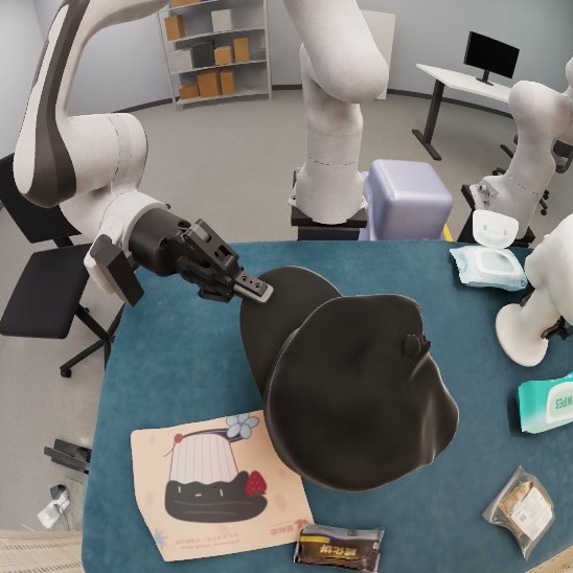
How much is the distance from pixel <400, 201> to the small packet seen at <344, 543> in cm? Around 71.8 cm.
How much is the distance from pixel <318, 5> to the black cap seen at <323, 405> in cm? Around 49.0 cm.
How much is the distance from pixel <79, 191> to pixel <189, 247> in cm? Around 15.4 cm.
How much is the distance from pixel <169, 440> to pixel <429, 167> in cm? Around 92.3 cm.
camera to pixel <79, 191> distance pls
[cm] Around 27.5 cm.
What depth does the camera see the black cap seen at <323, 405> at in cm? Around 17.7 cm.
